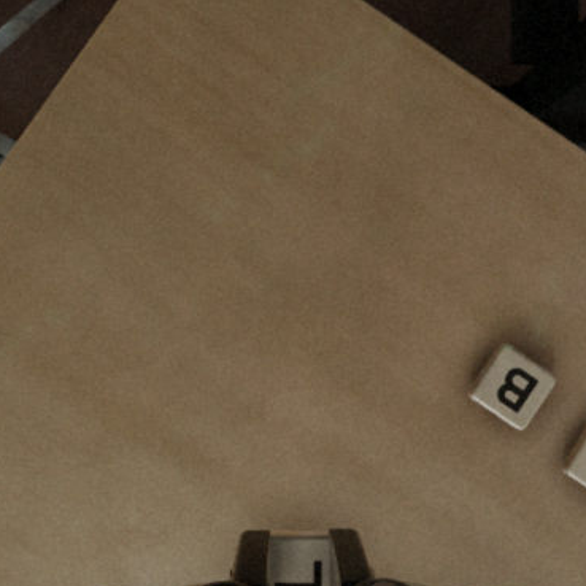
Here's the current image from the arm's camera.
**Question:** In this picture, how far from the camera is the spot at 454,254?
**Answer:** 20.6 cm

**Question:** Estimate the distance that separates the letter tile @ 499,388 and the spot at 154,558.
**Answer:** 11.1 cm

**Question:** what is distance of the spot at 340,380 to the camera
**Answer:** 20.4 cm

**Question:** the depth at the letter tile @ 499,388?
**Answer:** 20.0 cm

